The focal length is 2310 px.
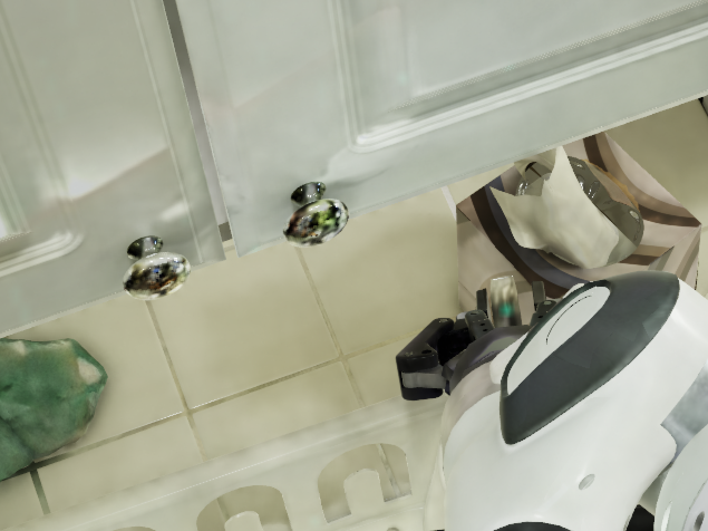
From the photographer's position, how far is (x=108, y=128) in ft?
3.107

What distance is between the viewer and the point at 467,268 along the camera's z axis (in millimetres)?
1512

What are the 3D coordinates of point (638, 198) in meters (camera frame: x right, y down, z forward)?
(0.178, -0.042, 1.452)

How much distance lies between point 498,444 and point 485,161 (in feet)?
0.454

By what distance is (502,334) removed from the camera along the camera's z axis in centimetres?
125.1

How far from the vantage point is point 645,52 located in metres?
1.045

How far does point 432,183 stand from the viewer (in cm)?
107.3

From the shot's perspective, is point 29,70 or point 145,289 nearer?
point 29,70

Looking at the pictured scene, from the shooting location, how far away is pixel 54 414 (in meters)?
1.536

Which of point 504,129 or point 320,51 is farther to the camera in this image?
point 504,129

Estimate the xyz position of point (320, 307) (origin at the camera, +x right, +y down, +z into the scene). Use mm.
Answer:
(-23, 29, 1579)

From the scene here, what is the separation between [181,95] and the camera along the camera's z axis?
0.953 m

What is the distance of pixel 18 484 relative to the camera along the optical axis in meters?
1.529

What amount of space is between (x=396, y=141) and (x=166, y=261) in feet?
0.381

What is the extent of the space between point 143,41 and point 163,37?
0.035 ft

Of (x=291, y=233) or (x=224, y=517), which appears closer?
(x=291, y=233)

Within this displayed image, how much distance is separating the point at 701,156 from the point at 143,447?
0.437 m
